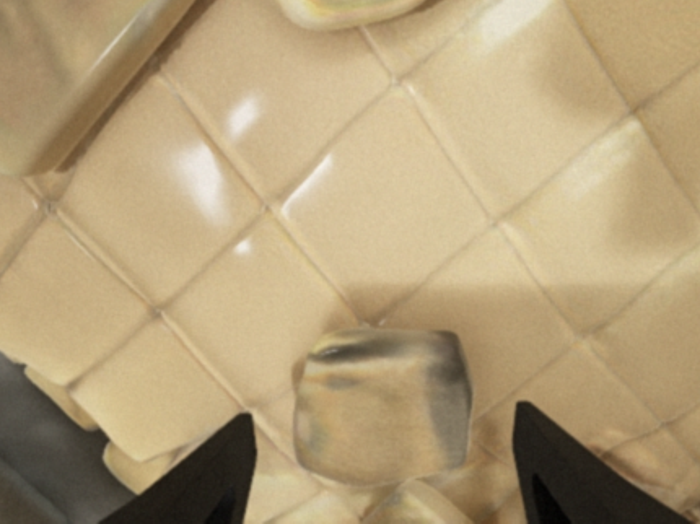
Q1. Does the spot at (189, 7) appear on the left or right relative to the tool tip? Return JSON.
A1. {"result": "left"}

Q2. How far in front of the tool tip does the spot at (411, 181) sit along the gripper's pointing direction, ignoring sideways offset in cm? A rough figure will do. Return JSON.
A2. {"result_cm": 2}

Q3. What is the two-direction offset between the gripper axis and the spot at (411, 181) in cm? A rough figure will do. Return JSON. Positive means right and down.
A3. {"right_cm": 1, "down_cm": -6}

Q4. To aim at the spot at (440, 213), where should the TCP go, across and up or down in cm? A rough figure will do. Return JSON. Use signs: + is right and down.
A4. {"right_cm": 1, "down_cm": -5}

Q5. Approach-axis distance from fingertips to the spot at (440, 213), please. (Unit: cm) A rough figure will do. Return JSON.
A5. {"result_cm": 2}

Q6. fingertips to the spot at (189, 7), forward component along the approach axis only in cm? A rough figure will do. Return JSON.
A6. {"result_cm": 3}

